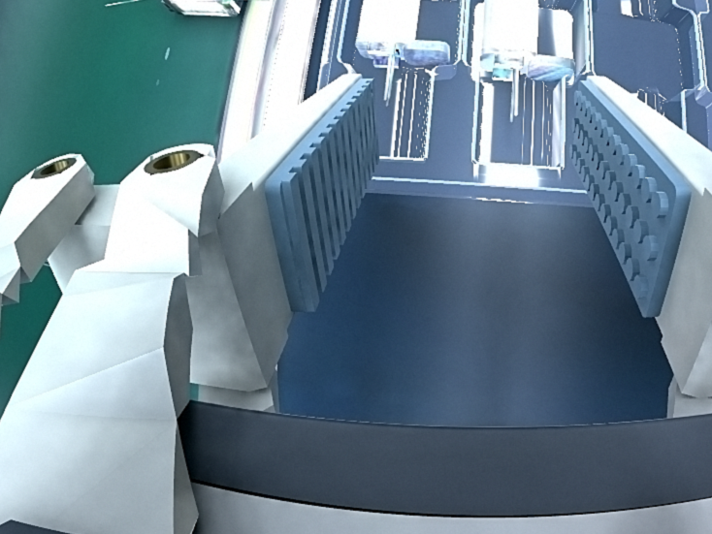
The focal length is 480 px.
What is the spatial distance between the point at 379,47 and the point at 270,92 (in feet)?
0.210

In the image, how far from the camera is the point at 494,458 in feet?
0.069

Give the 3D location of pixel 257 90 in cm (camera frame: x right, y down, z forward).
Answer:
(-5.2, -8.8, 23.2)

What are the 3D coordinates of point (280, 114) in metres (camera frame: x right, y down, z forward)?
(-0.038, -0.073, 0.225)

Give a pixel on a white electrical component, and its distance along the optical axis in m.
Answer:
(518, 35), 0.178 m

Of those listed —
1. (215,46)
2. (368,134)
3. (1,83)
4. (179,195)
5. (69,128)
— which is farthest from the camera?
(1,83)

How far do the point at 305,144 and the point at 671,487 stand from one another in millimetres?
57

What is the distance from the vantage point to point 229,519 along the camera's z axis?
2.0cm

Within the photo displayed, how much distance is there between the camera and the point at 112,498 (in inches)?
0.67

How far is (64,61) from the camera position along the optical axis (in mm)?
273

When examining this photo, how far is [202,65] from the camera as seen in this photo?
24.5 cm

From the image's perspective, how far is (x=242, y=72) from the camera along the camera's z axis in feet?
0.757

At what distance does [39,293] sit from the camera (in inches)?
10.73

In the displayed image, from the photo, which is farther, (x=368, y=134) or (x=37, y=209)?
(x=368, y=134)

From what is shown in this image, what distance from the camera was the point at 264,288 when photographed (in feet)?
0.181

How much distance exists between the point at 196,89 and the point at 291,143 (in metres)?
0.216

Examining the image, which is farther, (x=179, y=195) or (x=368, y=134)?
(x=368, y=134)
